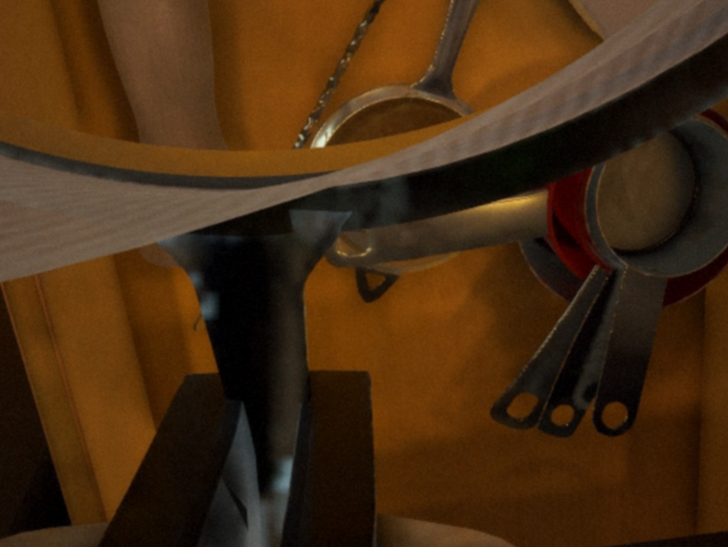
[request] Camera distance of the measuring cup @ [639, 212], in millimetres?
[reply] About 355 millimetres.
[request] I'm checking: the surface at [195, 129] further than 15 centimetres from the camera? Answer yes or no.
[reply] yes
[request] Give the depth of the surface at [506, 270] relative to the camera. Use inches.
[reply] Roughly 15.5 inches.
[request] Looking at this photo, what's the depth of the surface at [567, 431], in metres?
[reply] I'd estimate 0.359 metres.
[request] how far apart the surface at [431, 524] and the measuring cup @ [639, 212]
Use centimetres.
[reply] ~29.9 centimetres
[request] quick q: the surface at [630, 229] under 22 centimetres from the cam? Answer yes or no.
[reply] no
